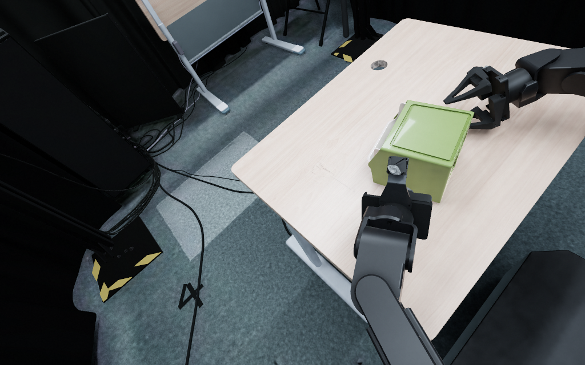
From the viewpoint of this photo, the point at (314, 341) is 103.1 cm away.
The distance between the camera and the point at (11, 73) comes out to 115.0 cm.
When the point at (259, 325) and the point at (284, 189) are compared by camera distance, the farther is the point at (259, 325).
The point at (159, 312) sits 126.0 cm from the camera.
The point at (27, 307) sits 106.8 cm from the camera.
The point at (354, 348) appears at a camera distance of 98.6 cm.
